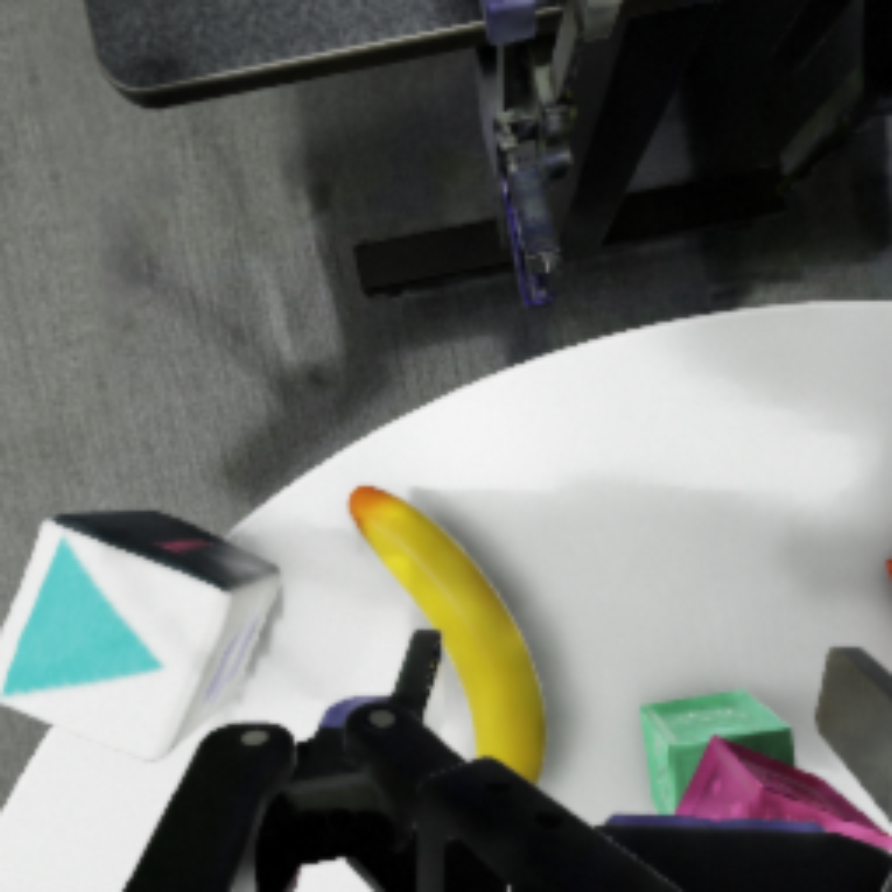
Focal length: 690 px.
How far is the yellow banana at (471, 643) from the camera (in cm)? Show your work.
Physical span ≈ 14.9 cm
Endpoints: (393, 493), (541, 776)
Span in pixels = √((541 - 393)² + (776 - 493)²) = 319 px
Distance = focal length × physical span / span in pixels = 690 × 14.9 / 319 = 32.2 cm
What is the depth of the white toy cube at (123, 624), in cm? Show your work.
Physical span ≈ 9.8 cm
Endpoints: (21, 584), (244, 673)
Span in pixels = √((244 - 21)² + (673 - 584)²) = 240 px
Distance = focal length × physical span / span in pixels = 690 × 9.8 / 240 = 28.2 cm
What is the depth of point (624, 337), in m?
0.332
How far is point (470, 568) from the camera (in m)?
0.317
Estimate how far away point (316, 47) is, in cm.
30.4
